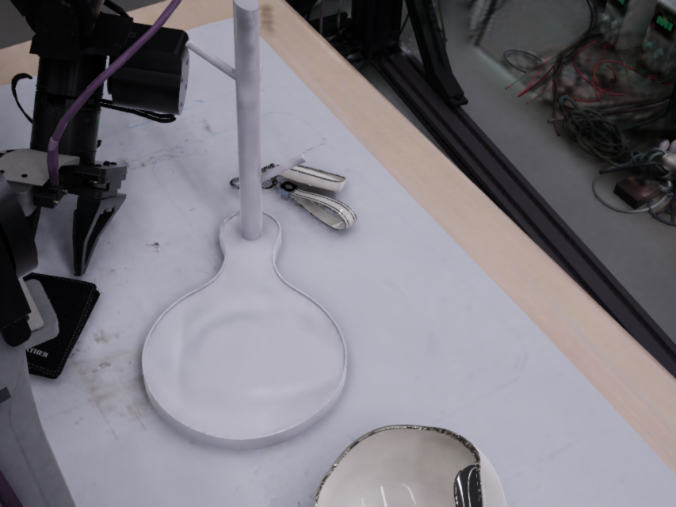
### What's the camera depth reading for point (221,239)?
0.964 m

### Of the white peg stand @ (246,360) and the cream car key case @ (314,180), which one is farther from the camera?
the cream car key case

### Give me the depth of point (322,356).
0.877 m

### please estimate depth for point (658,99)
2.195 m

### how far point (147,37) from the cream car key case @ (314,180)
0.251 m

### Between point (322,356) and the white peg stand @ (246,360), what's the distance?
0.063 m

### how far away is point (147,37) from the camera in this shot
0.810 m

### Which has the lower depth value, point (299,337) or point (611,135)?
point (299,337)

